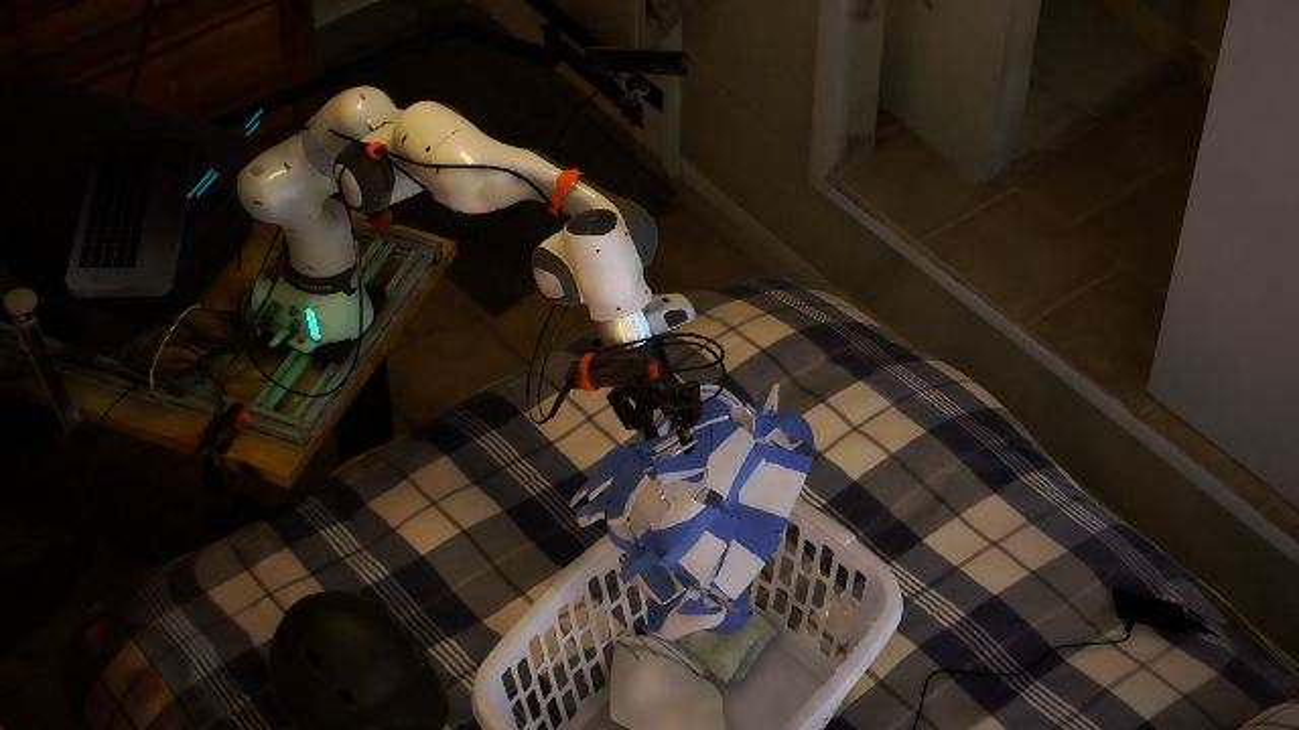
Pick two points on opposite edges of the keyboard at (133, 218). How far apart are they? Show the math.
Actual span ≈ 17.9 cm
Endpoints: (81, 209), (182, 228)
Span in pixels = sqrt((182 - 81)^2 + (228 - 209)^2) = 103 px
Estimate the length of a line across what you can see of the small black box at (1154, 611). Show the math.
Actual span ≈ 11.1 cm
Endpoints: (1114, 610), (1185, 612)
Span in pixels = sqrt((1185 - 1114)^2 + (612 - 610)^2) = 71 px
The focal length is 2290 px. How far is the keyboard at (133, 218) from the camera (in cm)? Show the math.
Distance from the camera = focal length * actual span / span in pixels = 2290 * 17.9 / 103 = 398.0 cm
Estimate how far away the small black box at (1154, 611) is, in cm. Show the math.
Distance from the camera = focal length * actual span / span in pixels = 2290 * 11.1 / 71 = 358.0 cm
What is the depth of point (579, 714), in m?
3.449
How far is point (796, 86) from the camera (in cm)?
472.6
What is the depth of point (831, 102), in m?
4.616
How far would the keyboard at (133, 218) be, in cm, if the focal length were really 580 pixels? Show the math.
Distance from the camera = focal length * actual span / span in pixels = 580 * 17.9 / 103 = 100.8 cm
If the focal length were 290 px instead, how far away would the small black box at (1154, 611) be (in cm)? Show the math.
Distance from the camera = focal length * actual span / span in pixels = 290 * 11.1 / 71 = 45.3 cm
